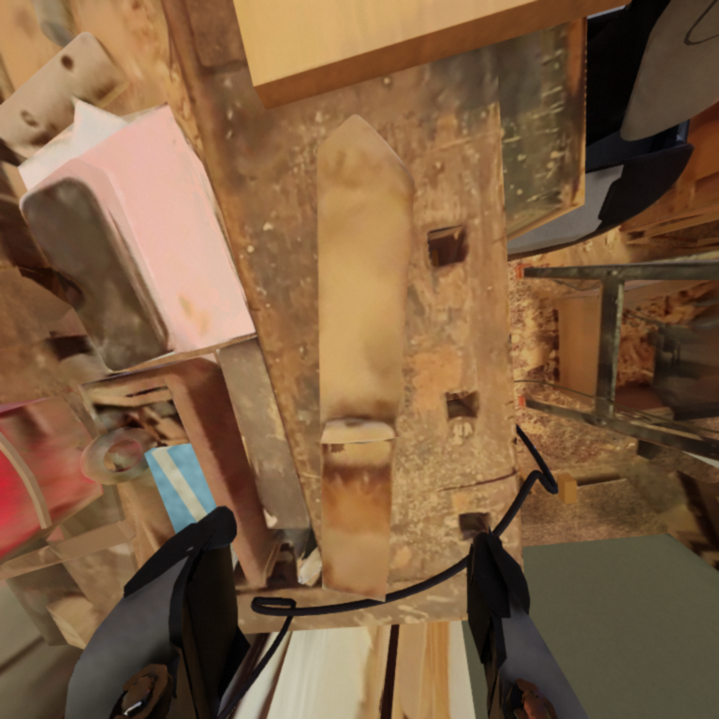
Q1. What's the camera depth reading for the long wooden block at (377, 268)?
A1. Estimated at 14.3 cm.

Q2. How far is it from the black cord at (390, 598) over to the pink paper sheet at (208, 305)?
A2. 35.4 cm or so.

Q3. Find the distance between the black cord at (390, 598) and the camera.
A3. Around 23.7 cm.

